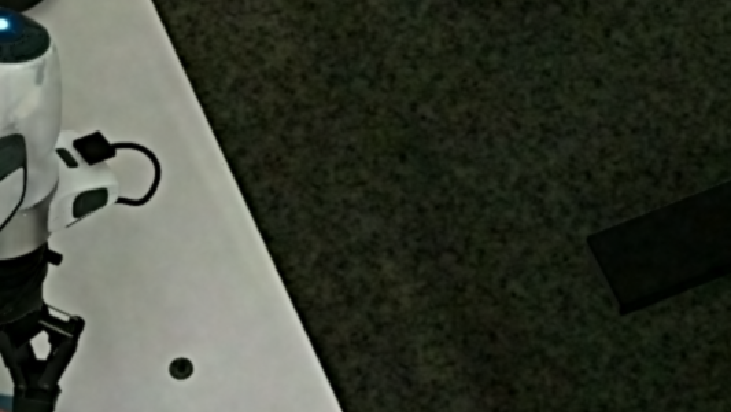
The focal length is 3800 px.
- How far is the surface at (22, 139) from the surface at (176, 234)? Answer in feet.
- Just about 1.7 feet.
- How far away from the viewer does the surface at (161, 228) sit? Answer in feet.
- 10.0 feet, roughly.
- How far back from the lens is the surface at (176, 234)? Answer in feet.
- Close to 10.0 feet.
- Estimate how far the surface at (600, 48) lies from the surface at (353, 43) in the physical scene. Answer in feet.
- About 0.8 feet apart.
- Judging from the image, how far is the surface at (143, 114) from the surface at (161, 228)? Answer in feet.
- About 0.3 feet, straight-line.
